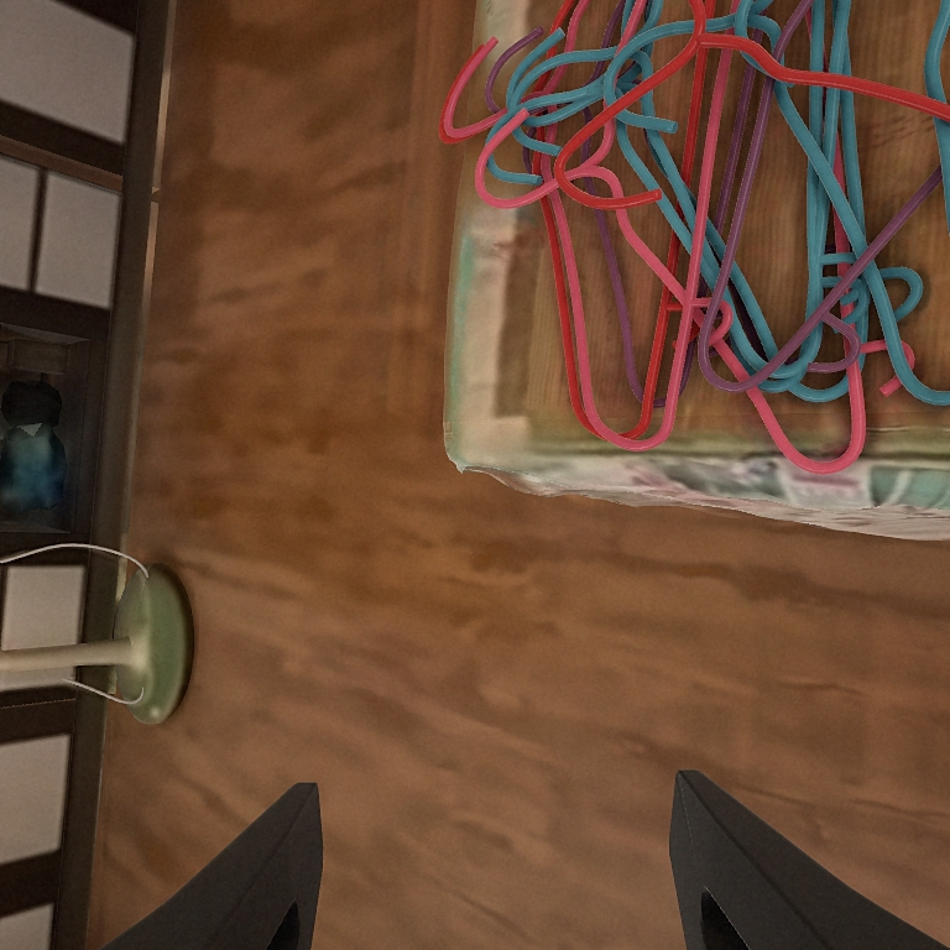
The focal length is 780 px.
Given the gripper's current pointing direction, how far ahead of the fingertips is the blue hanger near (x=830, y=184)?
33.3 centimeters
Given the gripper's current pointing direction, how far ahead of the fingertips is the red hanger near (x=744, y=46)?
35.8 centimeters
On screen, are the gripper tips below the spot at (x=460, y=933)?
no
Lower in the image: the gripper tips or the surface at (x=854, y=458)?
the gripper tips
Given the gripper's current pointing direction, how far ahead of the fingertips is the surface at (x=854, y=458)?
28.4 centimeters
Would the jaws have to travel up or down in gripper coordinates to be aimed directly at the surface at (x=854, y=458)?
down
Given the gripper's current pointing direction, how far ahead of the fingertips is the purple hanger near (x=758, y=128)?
36.2 centimeters
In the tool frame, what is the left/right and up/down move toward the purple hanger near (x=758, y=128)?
14.6 centimeters to the right; 11.6 centimeters up
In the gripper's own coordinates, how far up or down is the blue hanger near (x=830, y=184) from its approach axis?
8.7 centimeters up
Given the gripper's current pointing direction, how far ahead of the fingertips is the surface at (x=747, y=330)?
35.0 centimeters
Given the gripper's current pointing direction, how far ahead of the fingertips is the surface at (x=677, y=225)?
38.4 centimeters
